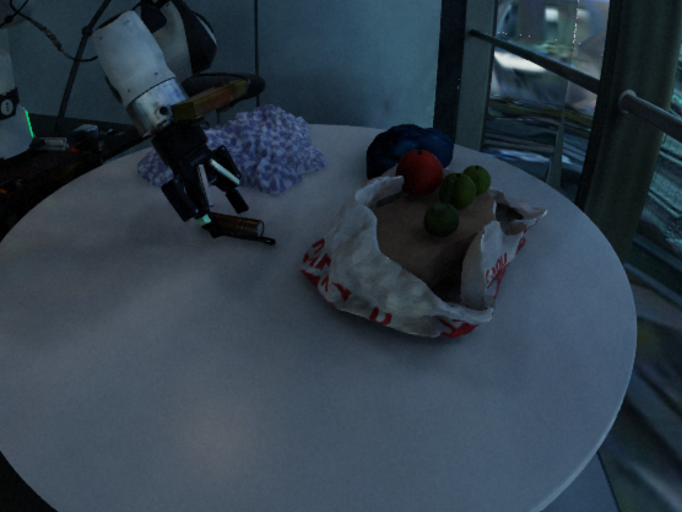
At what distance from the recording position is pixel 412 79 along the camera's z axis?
2.15 m

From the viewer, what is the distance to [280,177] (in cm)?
75.6

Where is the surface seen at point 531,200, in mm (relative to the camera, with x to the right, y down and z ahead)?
(344, -90, 727)

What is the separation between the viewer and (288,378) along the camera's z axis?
41.4cm

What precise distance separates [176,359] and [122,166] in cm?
58.5

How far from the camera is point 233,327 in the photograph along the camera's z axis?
18.54 inches

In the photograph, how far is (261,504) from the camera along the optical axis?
303 mm

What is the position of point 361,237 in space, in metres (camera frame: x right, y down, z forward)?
(0.020, -0.019, 0.438)

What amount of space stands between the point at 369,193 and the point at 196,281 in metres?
0.24

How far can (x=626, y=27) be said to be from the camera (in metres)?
0.65

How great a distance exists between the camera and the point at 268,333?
18.33 inches

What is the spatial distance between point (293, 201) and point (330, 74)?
1686 millimetres

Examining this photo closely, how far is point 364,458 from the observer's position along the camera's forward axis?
0.34m

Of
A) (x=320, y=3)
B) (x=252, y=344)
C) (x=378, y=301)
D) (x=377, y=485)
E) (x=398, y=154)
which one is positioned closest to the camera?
(x=377, y=485)

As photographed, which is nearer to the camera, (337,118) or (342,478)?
(342,478)

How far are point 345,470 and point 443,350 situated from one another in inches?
6.76

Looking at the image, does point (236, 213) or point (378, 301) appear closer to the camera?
point (378, 301)

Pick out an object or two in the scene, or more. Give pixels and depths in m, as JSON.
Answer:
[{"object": "red fruit", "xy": [420, 177], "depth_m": 0.554}]
